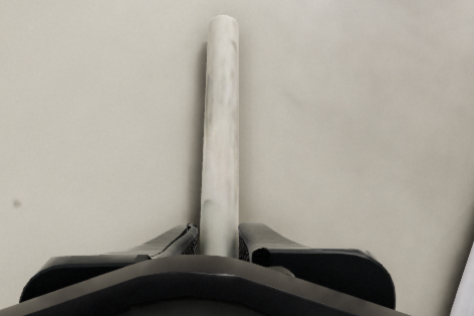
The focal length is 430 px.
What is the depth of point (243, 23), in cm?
21.5
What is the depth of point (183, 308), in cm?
6.6
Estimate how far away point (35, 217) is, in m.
0.170
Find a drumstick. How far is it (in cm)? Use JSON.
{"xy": [226, 169], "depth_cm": 16.5}
